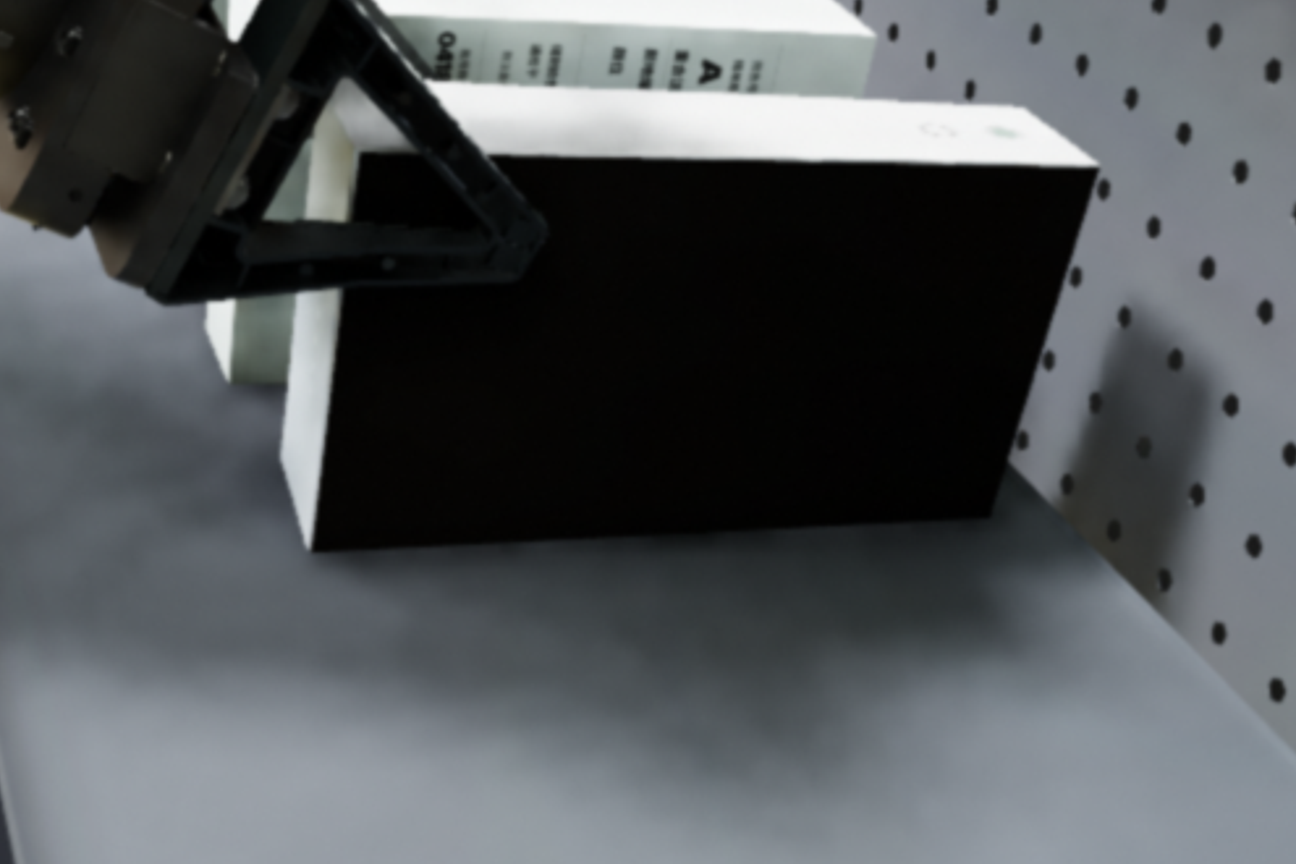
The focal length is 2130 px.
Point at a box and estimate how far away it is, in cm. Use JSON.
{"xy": [747, 367], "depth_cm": 48.7}
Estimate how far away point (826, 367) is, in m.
0.496
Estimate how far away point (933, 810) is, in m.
0.433
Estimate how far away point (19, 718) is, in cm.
40.5
